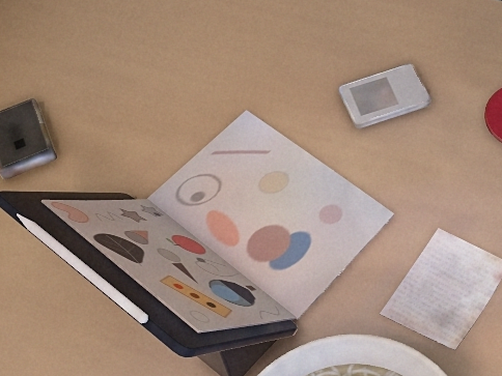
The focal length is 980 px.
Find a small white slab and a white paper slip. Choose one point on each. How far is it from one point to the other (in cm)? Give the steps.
Small white slab: at (360, 99), depth ~ 107.6 cm
White paper slip: at (427, 293), depth ~ 94.0 cm
Difference in the image plane ~ 20.6 cm
Depth difference = 107.6 - 94.0 = 13.6 cm
Straight-line distance = sqrt(difference in the image plane**2 + depth difference**2) = sqrt(20.6**2 + 13.6**2) = 24.7 cm
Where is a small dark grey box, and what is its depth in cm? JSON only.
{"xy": [30, 146], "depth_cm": 106.7}
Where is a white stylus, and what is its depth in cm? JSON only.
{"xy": [120, 299], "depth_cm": 79.3}
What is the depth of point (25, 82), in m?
1.150
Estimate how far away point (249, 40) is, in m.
1.156
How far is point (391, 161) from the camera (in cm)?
103.7
